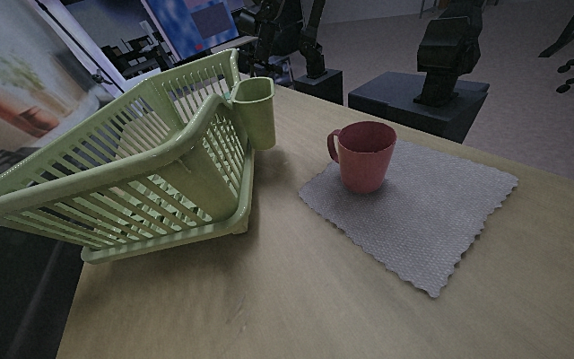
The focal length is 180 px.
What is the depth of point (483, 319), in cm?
17.0
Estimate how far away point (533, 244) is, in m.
0.199
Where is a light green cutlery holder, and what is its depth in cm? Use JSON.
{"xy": [254, 117], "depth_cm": 28.7}
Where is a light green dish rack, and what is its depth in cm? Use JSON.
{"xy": [169, 193], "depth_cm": 34.4}
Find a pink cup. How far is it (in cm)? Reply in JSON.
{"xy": [364, 139], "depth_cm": 29.6}
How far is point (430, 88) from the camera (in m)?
0.389
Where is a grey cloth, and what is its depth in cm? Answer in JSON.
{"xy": [400, 222], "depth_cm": 24.9}
